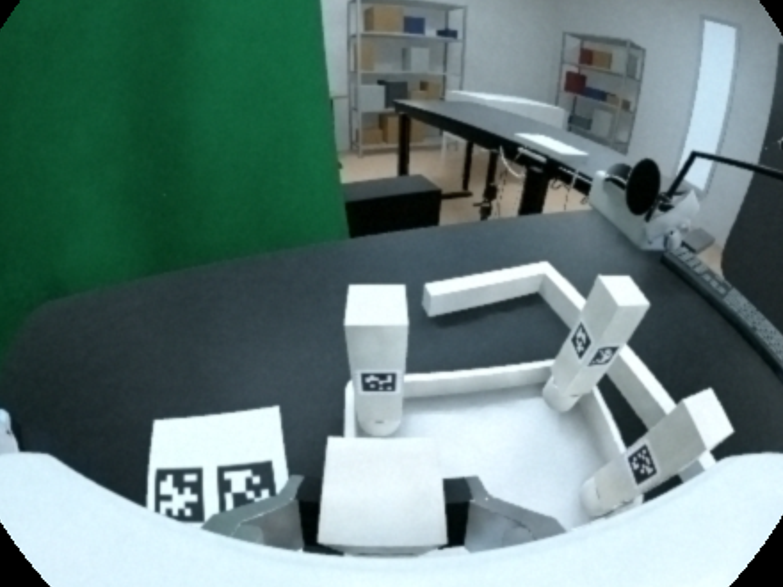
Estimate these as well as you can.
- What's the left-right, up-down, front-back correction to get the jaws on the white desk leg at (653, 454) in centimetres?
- Should be 14.5 cm to the right, 2.2 cm down and 2.8 cm forward.
